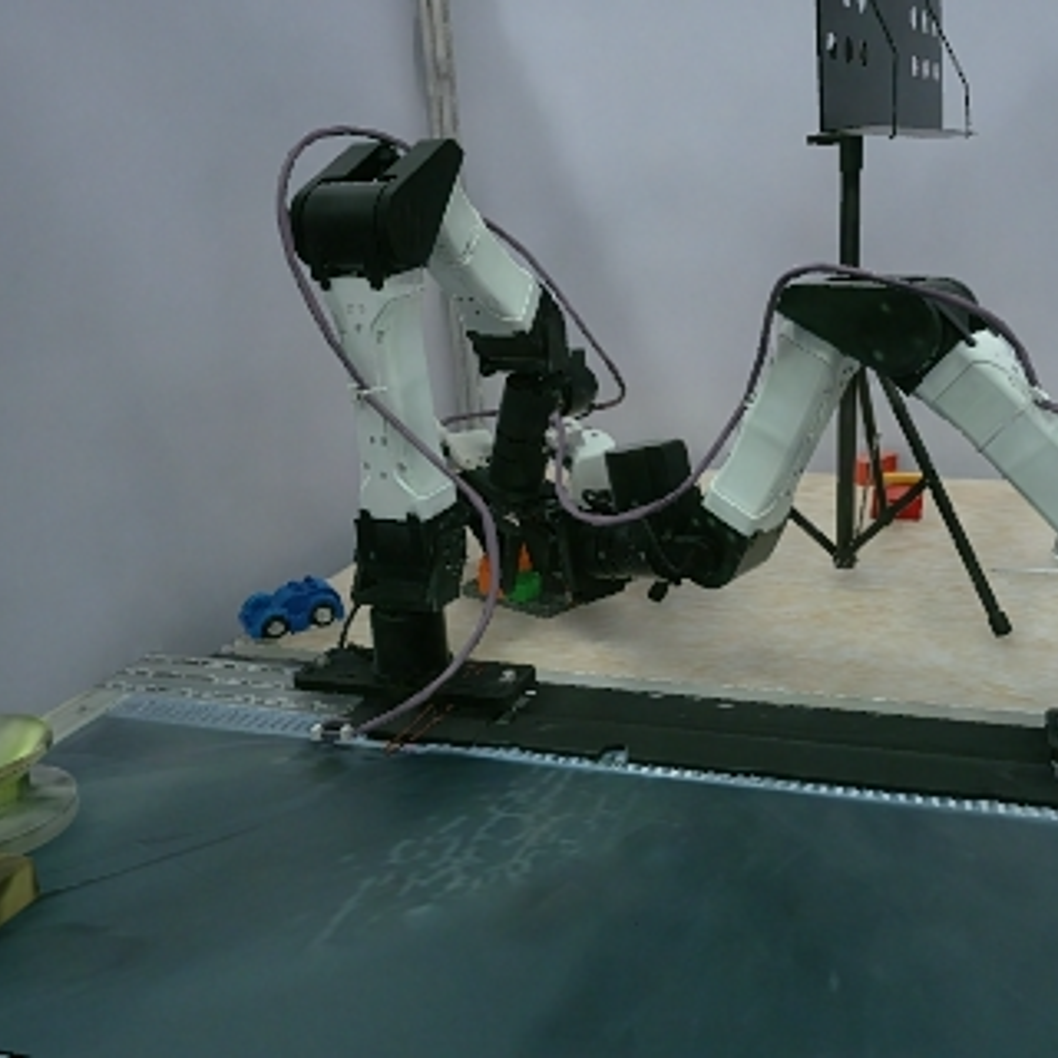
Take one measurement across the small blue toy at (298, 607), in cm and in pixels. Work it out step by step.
Physical size ≈ 9.5 cm
Edge pixels: (241, 628), (336, 594)
Size in the image = sqrt((336 - 241)^2 + (628 - 594)^2) = 101 px
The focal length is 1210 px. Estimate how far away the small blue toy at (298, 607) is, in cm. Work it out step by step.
Depth = focal length * physical size / size in the image = 1210 * 9.5 / 101 = 113.8 cm
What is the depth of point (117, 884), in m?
0.778
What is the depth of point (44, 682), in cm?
102.9
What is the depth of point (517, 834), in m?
0.815
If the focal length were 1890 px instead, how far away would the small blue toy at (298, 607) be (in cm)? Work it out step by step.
Depth = focal length * physical size / size in the image = 1890 * 9.5 / 101 = 177.8 cm
